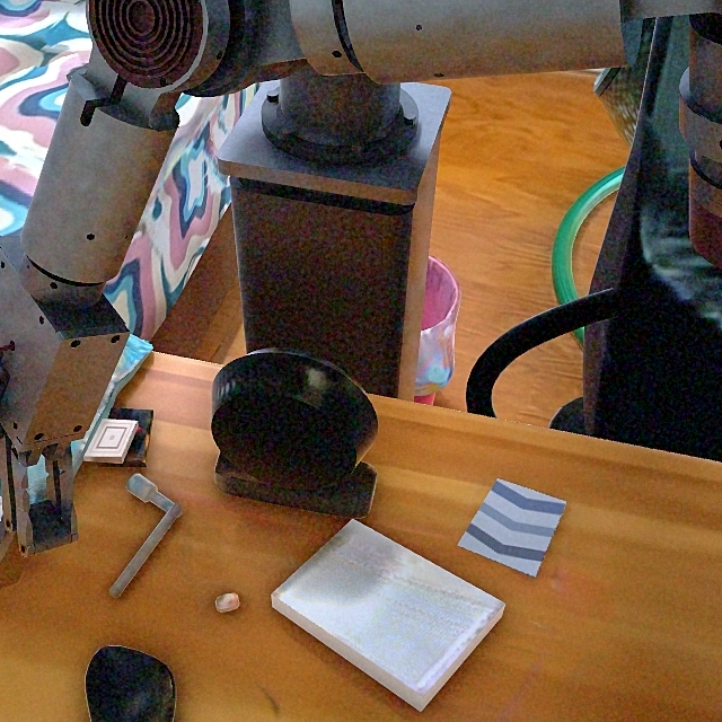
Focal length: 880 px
[INFO] extra depth of the striped card at pixel <509, 529> over point <402, 661>: 8.8 cm.
[INFO] the small white box at pixel <109, 447> vs the white flat box at pixel <392, 610> nearer: The white flat box.
[INFO] camera-to-black upright disc at pixel <301, 449> distance: 55.3 cm.
